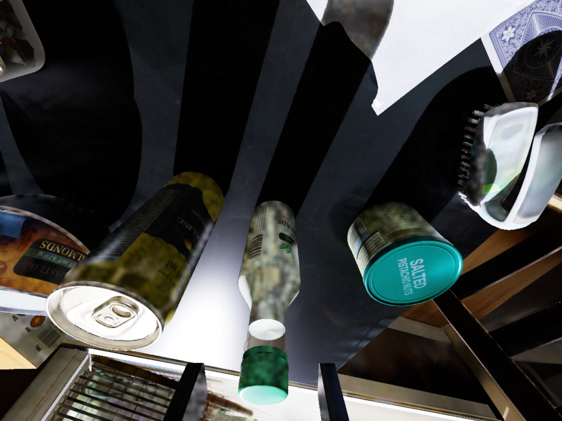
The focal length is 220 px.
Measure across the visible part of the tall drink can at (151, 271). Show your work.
Actual size ≈ 5.7 cm
Endpoints: (114, 230), (179, 302)
Size in the image = sqrt((179 - 114)^2 + (302 - 230)^2) = 97 px
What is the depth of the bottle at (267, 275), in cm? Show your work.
Actual size ≈ 4.5 cm
Endpoints: (238, 275), (300, 277)
Size in the image = sqrt((300 - 238)^2 + (277 - 275)^2) = 62 px
Distance from the camera = focal length * actual size / size in the image = 220 * 4.5 / 62 = 16.0 cm
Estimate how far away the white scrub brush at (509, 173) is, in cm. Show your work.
Actual size ≈ 10.2 cm
Endpoints: (503, 229), (517, 102)
Size in the image = sqrt((517 - 503)^2 + (229 - 102)^2) = 128 px
Distance from the camera = focal length * actual size / size in the image = 220 * 10.2 / 128 = 17.5 cm
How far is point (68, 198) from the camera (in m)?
0.236
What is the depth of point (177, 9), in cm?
15.8
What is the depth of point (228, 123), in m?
0.197
